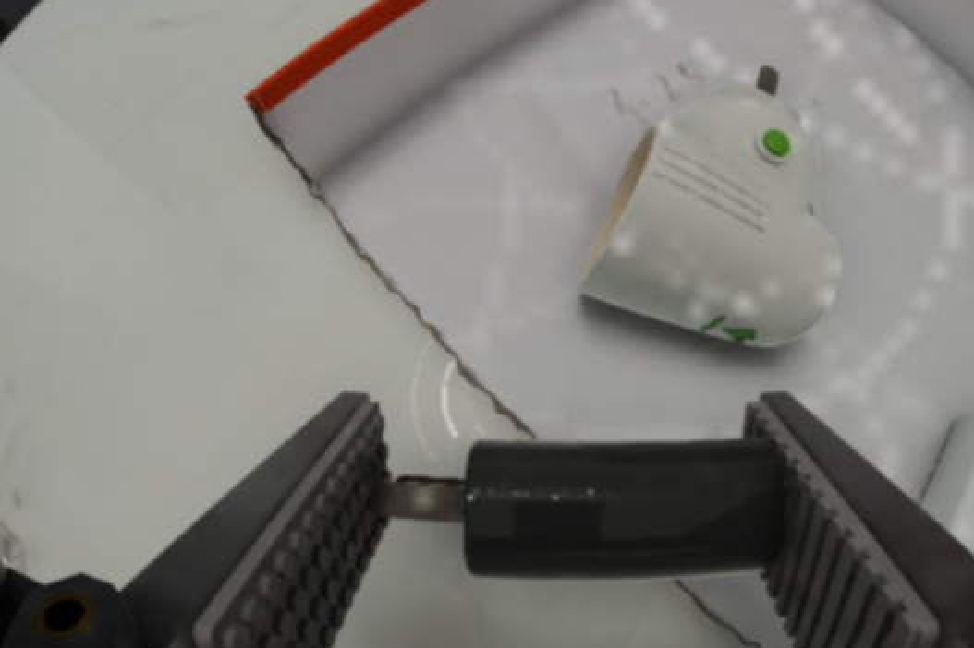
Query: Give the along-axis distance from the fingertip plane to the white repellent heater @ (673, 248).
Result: Something like 0.022 metres.
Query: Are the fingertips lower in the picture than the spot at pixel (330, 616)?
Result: No.
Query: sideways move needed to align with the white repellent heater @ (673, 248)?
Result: 0.021 metres right to line up with the white repellent heater @ (673, 248).
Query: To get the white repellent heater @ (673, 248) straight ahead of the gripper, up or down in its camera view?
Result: Shift up.
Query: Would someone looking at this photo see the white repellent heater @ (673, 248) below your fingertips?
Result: No.
